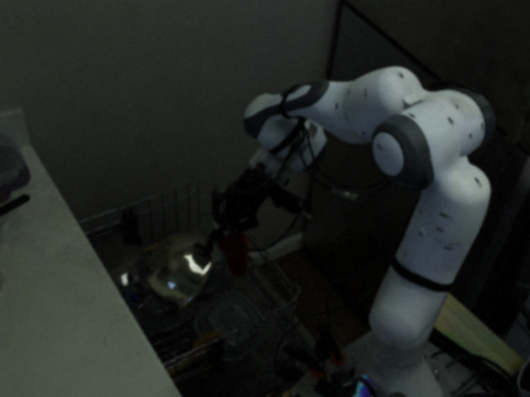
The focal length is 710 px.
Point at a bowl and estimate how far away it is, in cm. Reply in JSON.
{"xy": [181, 252], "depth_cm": 148.6}
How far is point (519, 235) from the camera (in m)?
2.042
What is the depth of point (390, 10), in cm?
189.5
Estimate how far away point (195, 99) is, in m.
2.034
